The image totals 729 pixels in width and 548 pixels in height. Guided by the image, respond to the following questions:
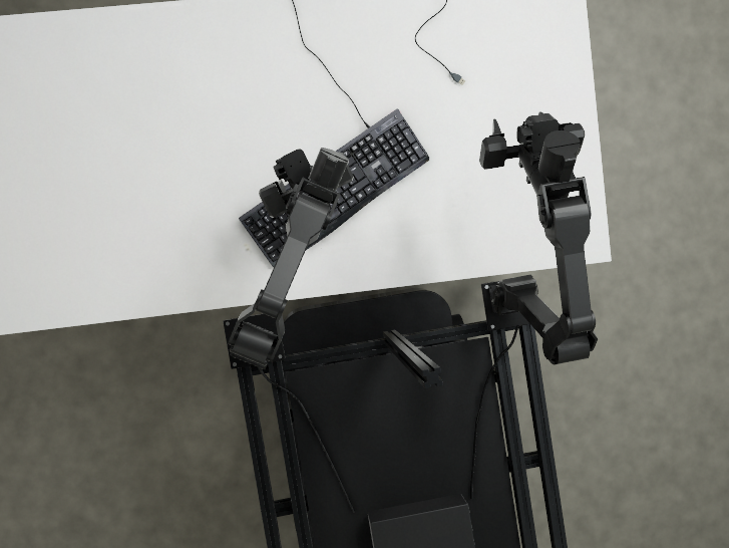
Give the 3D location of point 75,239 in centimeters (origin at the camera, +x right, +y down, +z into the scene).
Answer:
(-64.6, -7.7, 154.4)

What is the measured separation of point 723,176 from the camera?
2.469 meters

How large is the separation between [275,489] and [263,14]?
60.65 inches

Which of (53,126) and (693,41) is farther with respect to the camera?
(693,41)

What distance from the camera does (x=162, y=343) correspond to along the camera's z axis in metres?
2.306

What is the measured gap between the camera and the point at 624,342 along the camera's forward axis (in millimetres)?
2455

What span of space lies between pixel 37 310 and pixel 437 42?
109.2 centimetres

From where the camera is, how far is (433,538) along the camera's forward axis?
1.586 metres

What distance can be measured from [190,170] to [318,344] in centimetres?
79.1

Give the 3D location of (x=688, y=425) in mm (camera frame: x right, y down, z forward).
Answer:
(1160, 541, 2488)

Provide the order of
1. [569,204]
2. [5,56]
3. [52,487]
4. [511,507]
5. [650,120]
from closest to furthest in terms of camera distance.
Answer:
[569,204], [5,56], [511,507], [52,487], [650,120]

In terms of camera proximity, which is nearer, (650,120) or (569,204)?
(569,204)

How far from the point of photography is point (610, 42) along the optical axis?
241.4 centimetres

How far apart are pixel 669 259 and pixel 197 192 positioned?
5.629ft

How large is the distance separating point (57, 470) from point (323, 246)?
1357mm

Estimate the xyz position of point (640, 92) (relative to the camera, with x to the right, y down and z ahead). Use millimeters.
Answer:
(963, -632, 2430)

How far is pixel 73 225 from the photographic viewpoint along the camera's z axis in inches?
60.73

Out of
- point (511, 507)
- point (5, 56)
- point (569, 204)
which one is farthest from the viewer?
point (511, 507)

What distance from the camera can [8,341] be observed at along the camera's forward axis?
2259 millimetres

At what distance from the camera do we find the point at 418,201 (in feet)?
5.293

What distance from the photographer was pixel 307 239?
1207mm

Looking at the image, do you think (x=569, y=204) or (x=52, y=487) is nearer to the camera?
(x=569, y=204)

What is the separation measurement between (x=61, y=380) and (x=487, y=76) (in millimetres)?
1660
